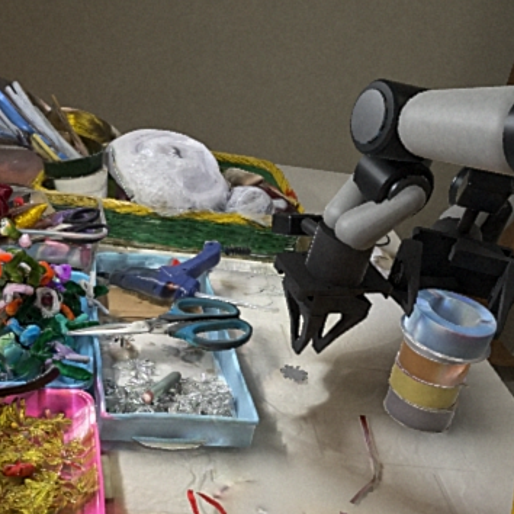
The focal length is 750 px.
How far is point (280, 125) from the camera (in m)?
2.233
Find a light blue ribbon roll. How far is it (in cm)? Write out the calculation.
Position in the image: (468, 331)
Opposite edges: (412, 313), (491, 339)
Size in pixels = sqrt((491 - 412)^2 + (339 - 313)^2) = 83 px
Actual size: about 7.3 cm
Depth = focal length * actual size / size in pixels = 750 * 7.3 / 83 = 66.0 cm
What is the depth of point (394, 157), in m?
0.640
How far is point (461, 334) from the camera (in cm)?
67.1
